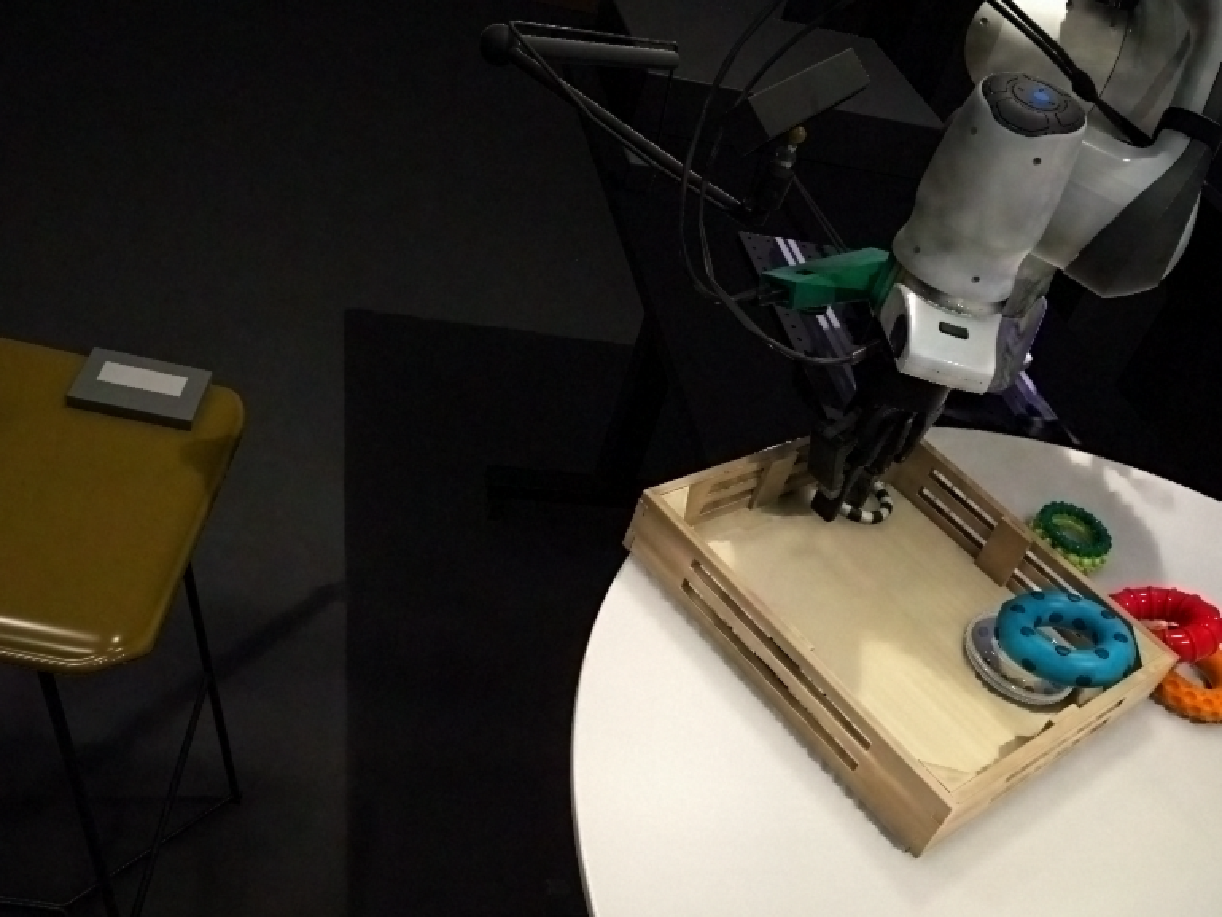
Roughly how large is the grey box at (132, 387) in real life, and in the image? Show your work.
Real size ≈ 13.4 cm
Edges: (76, 376), (203, 401)
Apparent size = √((203 - 76)² + (401 - 376)²) = 129 px
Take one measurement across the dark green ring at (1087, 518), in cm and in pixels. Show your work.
Real size ≈ 6.3 cm
Edges: (1042, 508), (1108, 552)
Apparent size = √((1108 - 1042)² + (552 - 508)²) = 79 px
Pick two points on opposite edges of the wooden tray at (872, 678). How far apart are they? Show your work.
Real size ≈ 30.4 cm
Edges: (761, 450), (1053, 764)
Apparent size = √((1053 - 761)² + (764 - 450)²) = 429 px
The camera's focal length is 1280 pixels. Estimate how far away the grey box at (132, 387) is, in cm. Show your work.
Depth = focal length × real size / apparent size = 1280 × 13.4 / 129 = 133.0 cm
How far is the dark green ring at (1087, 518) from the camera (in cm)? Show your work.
Depth = focal length × real size / apparent size = 1280 × 6.3 / 79 = 102.1 cm
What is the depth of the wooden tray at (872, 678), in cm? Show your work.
Depth = focal length × real size / apparent size = 1280 × 30.4 / 429 = 90.7 cm
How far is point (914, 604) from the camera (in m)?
0.977
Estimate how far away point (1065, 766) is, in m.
0.891
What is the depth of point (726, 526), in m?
0.987
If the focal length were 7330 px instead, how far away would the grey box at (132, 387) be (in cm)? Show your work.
Depth = focal length × real size / apparent size = 7330 × 13.4 / 129 = 761.4 cm
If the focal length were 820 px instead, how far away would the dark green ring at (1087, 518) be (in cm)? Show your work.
Depth = focal length × real size / apparent size = 820 × 6.3 / 79 = 65.4 cm
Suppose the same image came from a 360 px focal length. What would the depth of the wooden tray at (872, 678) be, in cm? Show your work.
Depth = focal length × real size / apparent size = 360 × 30.4 / 429 = 25.5 cm
